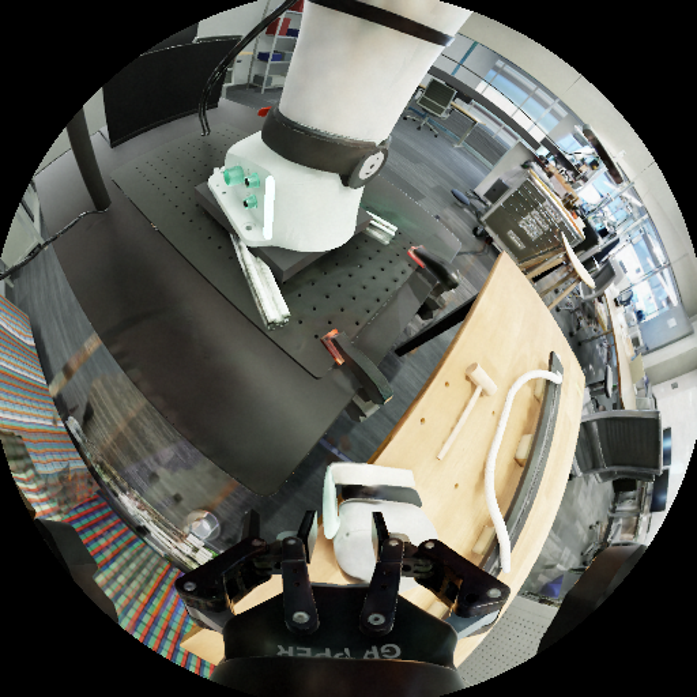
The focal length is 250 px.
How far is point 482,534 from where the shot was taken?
0.313 m

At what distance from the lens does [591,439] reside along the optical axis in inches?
33.48

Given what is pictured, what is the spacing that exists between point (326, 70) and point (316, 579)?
0.518 metres

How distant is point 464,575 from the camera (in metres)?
0.066

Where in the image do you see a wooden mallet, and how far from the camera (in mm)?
[483,383], 384 mm

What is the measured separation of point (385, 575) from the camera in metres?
0.072

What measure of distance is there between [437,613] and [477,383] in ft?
1.388

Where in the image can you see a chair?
[596, 433]

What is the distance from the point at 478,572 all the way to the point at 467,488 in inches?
13.46

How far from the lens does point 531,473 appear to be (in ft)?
1.083

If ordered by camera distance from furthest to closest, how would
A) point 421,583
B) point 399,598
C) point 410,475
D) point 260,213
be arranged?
point 410,475
point 260,213
point 421,583
point 399,598

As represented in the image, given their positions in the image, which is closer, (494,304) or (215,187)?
(215,187)

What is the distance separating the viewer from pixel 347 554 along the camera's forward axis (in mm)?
184

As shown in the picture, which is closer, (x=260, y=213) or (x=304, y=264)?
(x=260, y=213)

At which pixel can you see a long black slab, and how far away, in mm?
[539,448], 355 mm

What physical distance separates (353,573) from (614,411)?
1.449 metres

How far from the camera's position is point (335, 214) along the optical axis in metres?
0.235

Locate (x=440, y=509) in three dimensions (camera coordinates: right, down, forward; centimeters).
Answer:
(14.5, 25.4, 31.4)

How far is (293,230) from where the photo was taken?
9.39 inches

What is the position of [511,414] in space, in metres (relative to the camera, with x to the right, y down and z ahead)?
(0.338, 0.137, 0.426)

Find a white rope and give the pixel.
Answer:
(496,443)
